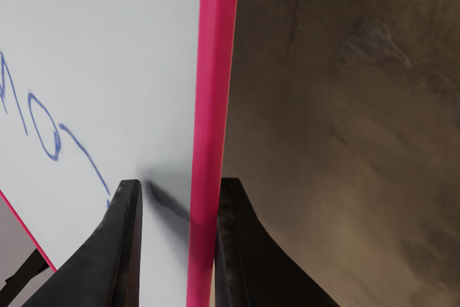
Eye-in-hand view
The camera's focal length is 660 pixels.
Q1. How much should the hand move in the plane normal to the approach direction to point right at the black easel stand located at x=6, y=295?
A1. left 0.128 m, down 0.200 m

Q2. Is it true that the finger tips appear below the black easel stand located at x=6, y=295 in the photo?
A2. no

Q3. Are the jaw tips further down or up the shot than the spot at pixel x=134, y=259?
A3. up

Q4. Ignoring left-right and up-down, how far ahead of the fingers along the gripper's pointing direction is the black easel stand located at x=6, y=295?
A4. approx. 0.240 m

